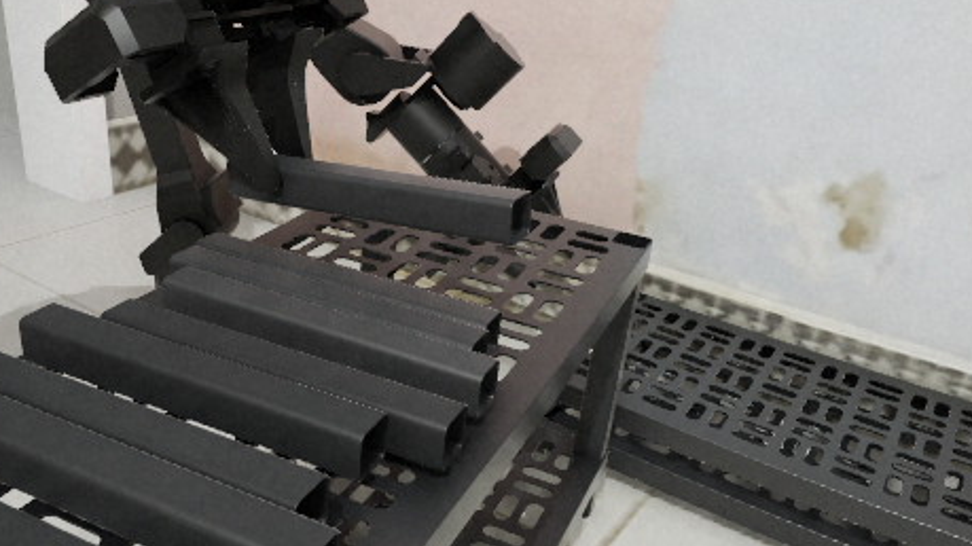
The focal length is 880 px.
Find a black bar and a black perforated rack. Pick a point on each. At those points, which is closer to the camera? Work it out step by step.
Black bar: at (388, 191), depth: about 42.8 cm
Black perforated rack: at (896, 519), depth: about 61.4 cm
Comparison: 42.8 < 61.4
Closer: black bar
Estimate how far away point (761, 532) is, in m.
0.672
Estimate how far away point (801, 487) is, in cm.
64.4
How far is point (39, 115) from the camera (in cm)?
118.7
